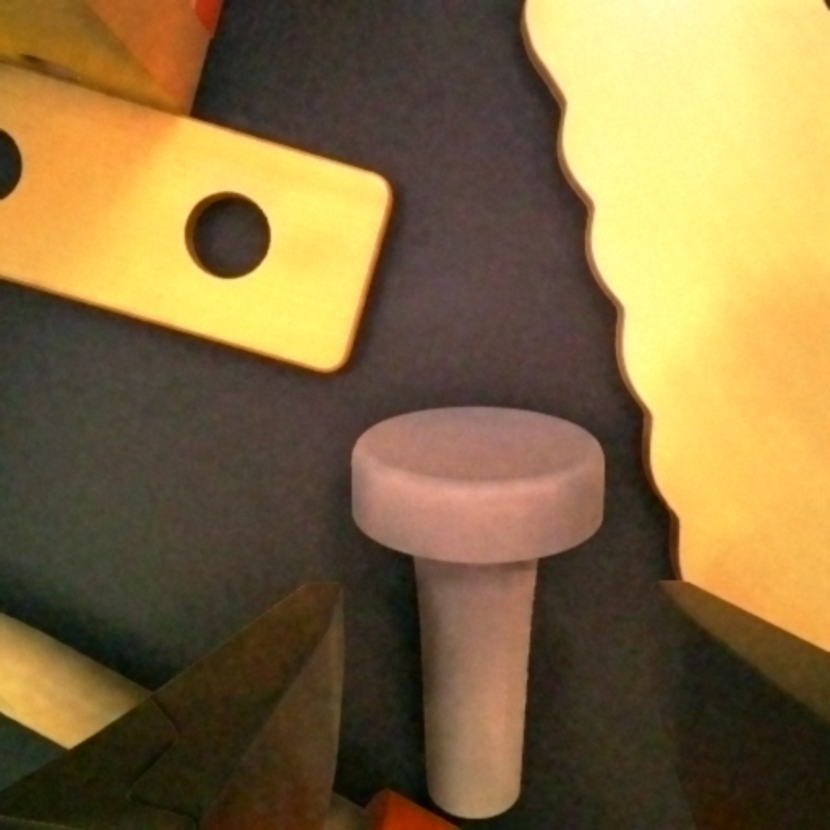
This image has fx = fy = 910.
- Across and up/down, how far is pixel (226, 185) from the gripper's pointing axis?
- It's 3.6 centimetres left and 4.9 centimetres up.
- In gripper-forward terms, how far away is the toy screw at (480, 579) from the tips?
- It's 0.8 centimetres.
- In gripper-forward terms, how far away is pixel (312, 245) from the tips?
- It's 3.4 centimetres.
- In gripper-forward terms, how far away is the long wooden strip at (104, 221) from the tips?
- It's 3.5 centimetres.
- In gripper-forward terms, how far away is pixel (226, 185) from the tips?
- It's 3.6 centimetres.
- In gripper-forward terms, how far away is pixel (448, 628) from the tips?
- It's 1.0 centimetres.
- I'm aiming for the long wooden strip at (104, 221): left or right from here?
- Confirmed: left.
